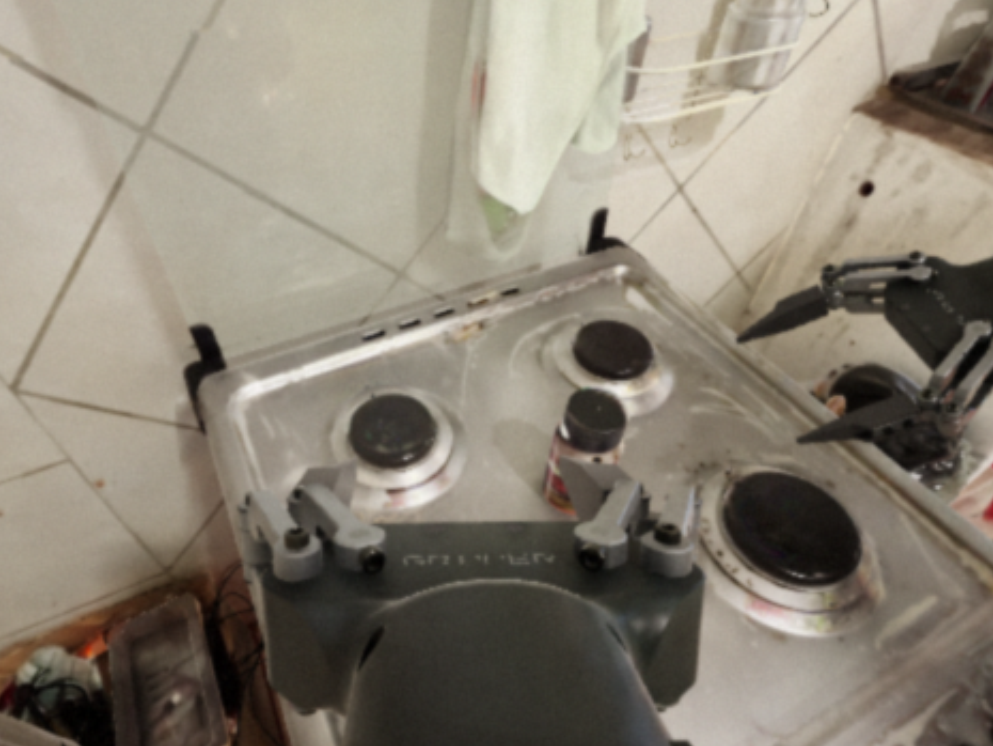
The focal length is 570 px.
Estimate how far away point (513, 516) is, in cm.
45.4
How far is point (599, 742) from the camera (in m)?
0.061
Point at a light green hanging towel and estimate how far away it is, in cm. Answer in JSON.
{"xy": [571, 69], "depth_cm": 52.0}
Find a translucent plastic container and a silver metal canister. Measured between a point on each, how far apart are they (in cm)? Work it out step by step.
Translucent plastic container: pixel (176, 729), depth ~ 88.6 cm
Silver metal canister: pixel (759, 3), depth ~ 63.8 cm
Gap across the image ~ 122.9 cm
Depth gap = 88.6 - 63.8 = 24.8 cm
Distance = sqrt(gap across the image**2 + depth gap**2) = sqrt(122.9**2 + 24.8**2) = 125.4 cm
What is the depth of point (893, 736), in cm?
34.3
